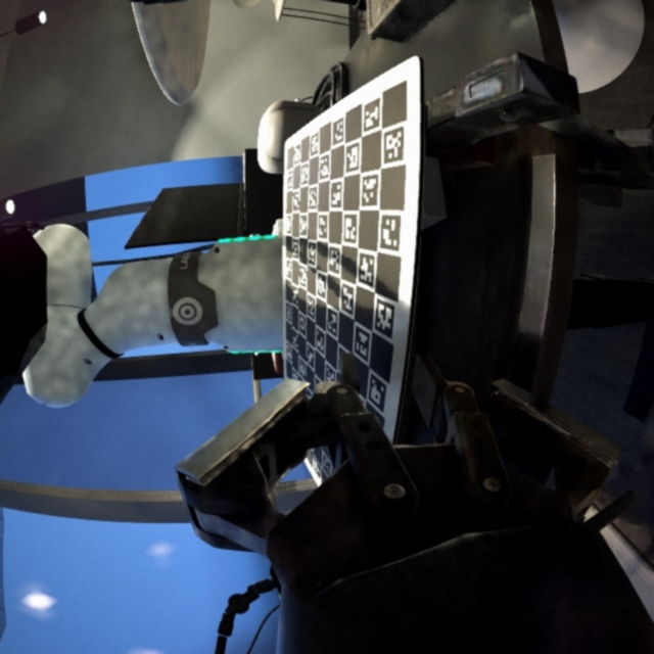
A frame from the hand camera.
> Depth check: which is nearer the camera, pixel (492, 634) or pixel (479, 354)?
Pixel (492, 634) is closer.
> Please tell me whether pixel (60, 357) or pixel (502, 287) is farther from the camera.
Looks like pixel (60, 357).
> What's the z-distance of pixel (636, 204) from the camera?
Approximately 0.548 meters.
> I need the actual distance from pixel (60, 357) to pixel (492, 634), not the on-screen one.
Just about 0.444 meters.
> I want to know how far pixel (437, 15) is from the camera.
Approximately 0.140 meters.
